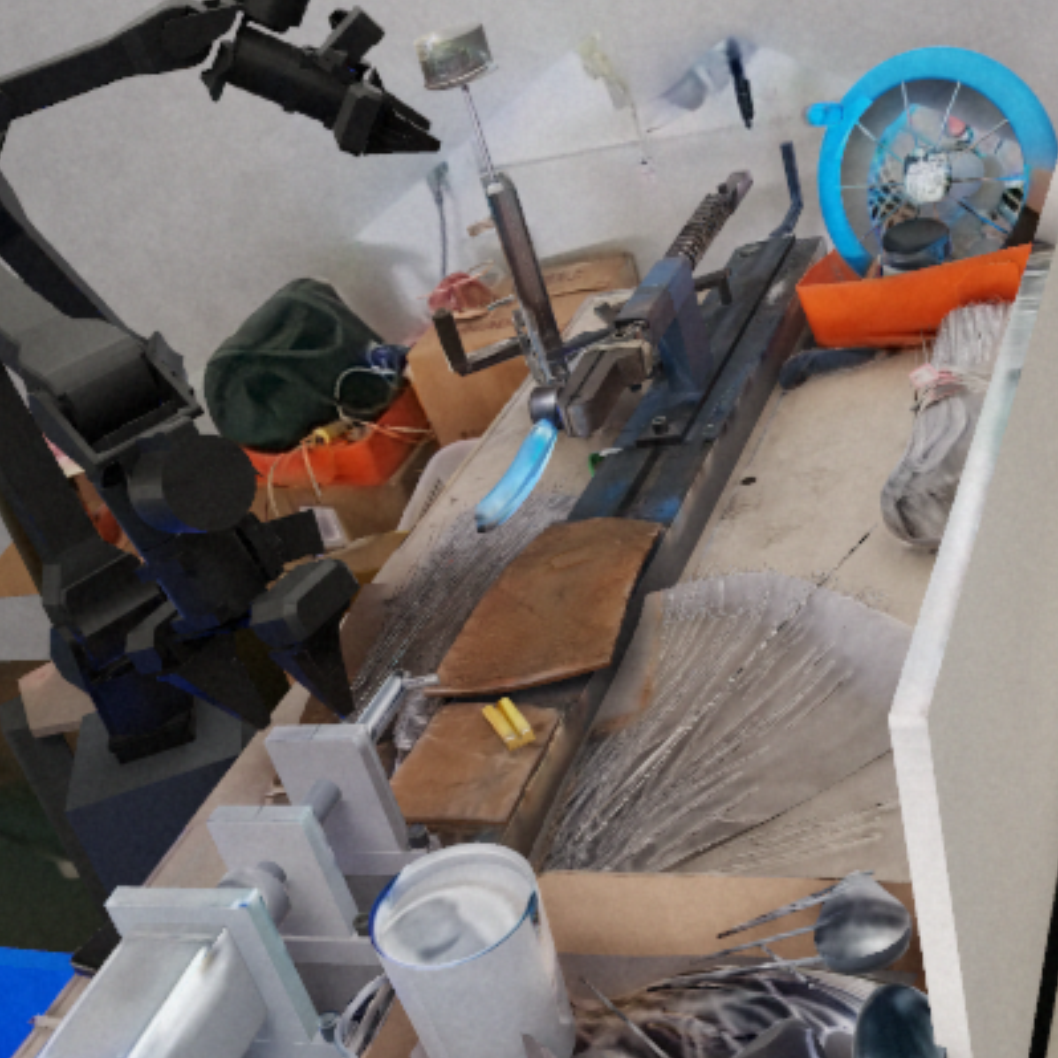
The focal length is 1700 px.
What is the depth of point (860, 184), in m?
1.70
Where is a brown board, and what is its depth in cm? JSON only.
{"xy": [560, 627], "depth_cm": 122.5}
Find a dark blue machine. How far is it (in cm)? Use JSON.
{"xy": [711, 372], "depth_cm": 156.4}
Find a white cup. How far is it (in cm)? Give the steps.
Pixel: (483, 958)
Opposite edges: (426, 856), (527, 1057)
Apparent span = sqrt((527 - 426)^2 + (1057 - 856)^2) = 225 px
Physical span ≈ 11.0 cm
Distance from the camera = focal length * physical span / apparent span = 1700 * 11.0 / 225 = 83.1 cm
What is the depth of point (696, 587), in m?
1.27
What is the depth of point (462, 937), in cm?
81.4
